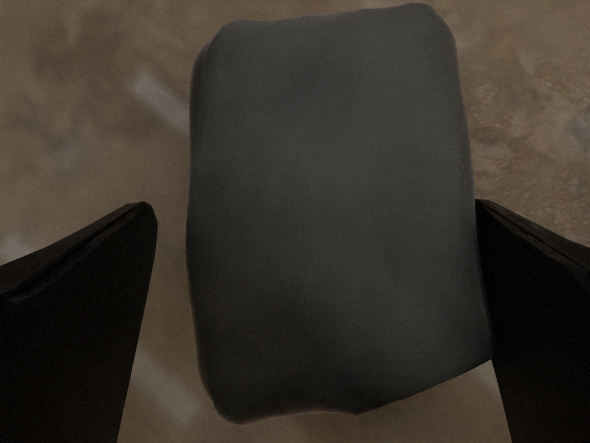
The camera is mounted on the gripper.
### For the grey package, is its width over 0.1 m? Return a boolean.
False

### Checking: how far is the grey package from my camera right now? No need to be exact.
~0.13 m

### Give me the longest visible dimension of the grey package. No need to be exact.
~0.10 m

